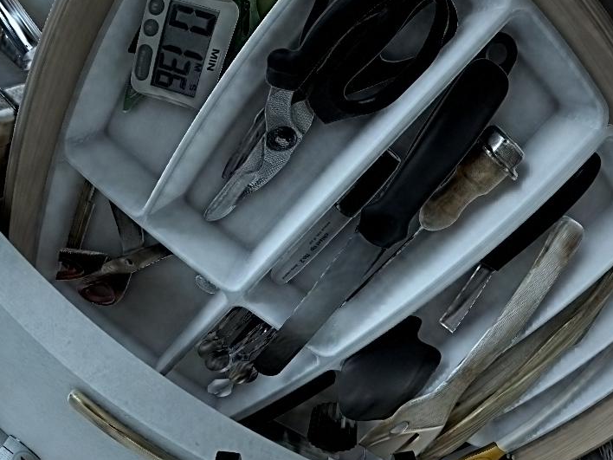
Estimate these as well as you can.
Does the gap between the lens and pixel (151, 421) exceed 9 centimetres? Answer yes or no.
Yes
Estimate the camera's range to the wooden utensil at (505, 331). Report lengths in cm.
23.3 centimetres
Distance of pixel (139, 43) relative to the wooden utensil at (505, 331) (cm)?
33.4 centimetres
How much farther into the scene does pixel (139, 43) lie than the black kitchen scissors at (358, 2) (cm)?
3.8 centimetres
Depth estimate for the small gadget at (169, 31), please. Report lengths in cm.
18.9 centimetres
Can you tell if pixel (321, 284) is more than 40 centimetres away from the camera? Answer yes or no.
No
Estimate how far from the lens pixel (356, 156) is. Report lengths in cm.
20.2 centimetres
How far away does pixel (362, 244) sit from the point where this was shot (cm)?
22.6 centimetres
